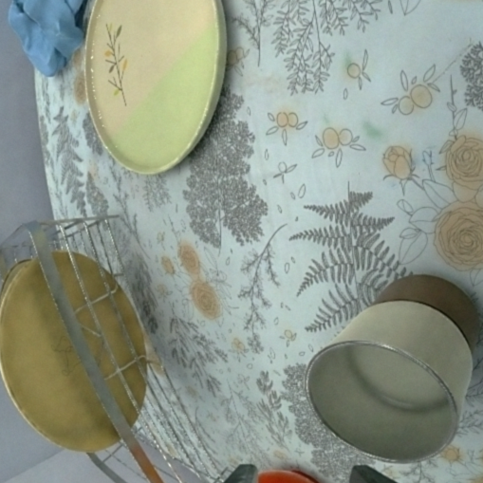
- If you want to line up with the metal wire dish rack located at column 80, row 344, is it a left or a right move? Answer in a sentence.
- The side of the gripper that the metal wire dish rack located at column 80, row 344 is on is the left.
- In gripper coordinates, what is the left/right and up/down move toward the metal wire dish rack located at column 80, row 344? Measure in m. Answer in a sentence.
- The sideways and vertical offset from the gripper's axis to the metal wire dish rack located at column 80, row 344 is 0.190 m to the left and 0.105 m down.
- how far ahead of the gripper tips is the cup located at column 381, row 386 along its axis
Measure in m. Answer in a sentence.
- Looking down the gripper's axis, the fingertips are behind the cup located at column 381, row 386 by 0.083 m.
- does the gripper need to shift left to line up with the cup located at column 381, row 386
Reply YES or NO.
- NO
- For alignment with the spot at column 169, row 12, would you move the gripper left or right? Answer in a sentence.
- In the photo, the spot at column 169, row 12 is found to the left of the gripper.
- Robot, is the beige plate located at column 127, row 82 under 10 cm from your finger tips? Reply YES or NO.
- NO
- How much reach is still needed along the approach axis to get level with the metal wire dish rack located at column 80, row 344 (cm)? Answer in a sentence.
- The along-axis distance from the fingertips to the metal wire dish rack located at column 80, row 344 works out to 17.4 cm.
